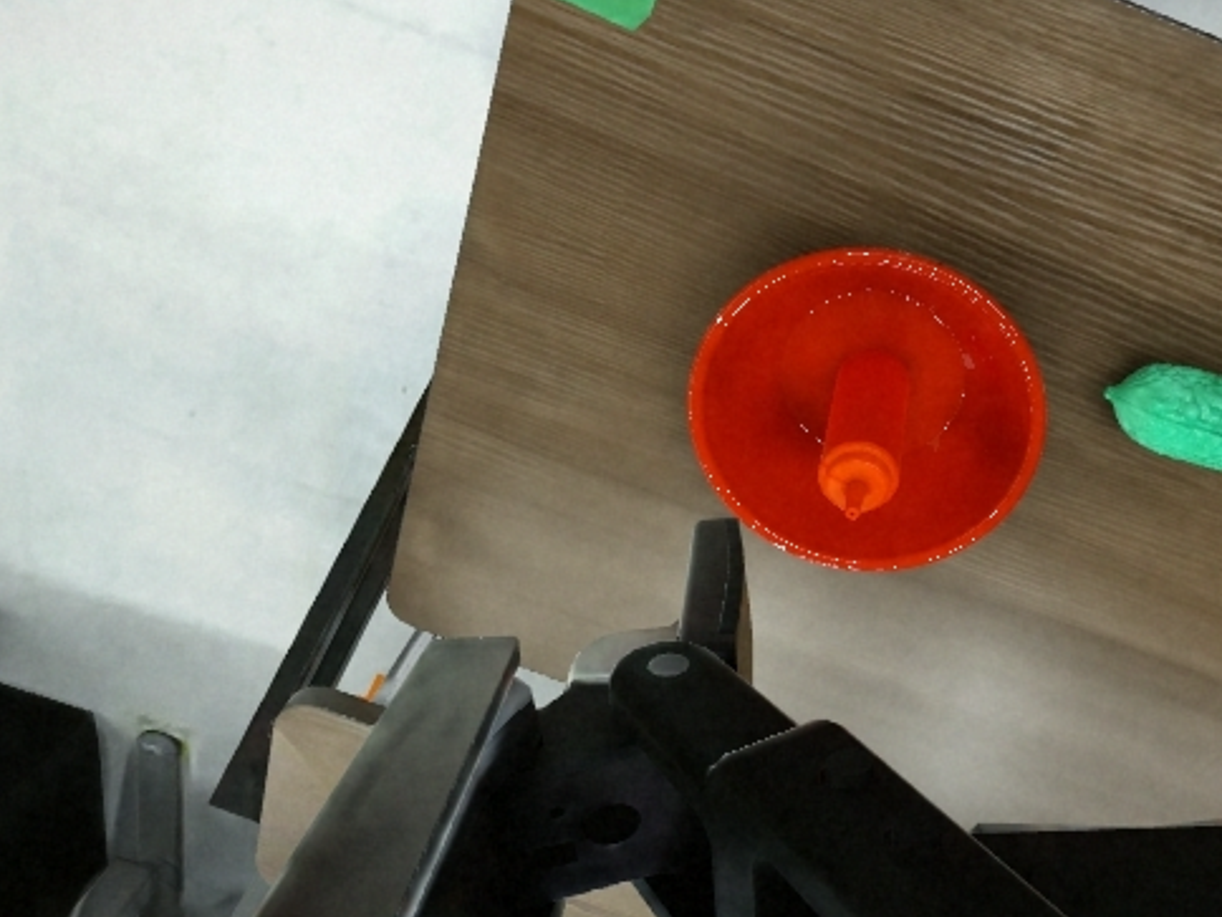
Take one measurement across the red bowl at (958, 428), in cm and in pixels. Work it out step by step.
Physical span: about 16.0 cm
Edge pixels: (687, 409), (1047, 409)
Span in the image = 1047 - 687 = 360 px
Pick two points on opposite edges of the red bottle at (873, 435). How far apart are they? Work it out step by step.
Physical span: about 3.3 cm
Edge pixels: (828, 428), (903, 440)
Span in the image = sqrt((903 - 828)^2 + (440 - 428)^2) = 76 px
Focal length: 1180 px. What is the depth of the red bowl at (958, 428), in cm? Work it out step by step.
Depth = focal length * physical span / span in the image = 1180 * 16.0 / 360 = 52.4 cm
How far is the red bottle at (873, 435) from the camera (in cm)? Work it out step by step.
Depth = focal length * physical span / span in the image = 1180 * 3.3 / 76 = 51.2 cm
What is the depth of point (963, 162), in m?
0.52
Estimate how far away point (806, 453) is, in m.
0.59
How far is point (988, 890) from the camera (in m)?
0.08
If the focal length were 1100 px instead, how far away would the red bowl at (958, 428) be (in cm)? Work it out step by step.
Depth = focal length * physical span / span in the image = 1100 * 16.0 / 360 = 48.9 cm
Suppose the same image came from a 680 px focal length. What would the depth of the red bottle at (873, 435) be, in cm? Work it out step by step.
Depth = focal length * physical span / span in the image = 680 * 3.3 / 76 = 29.5 cm
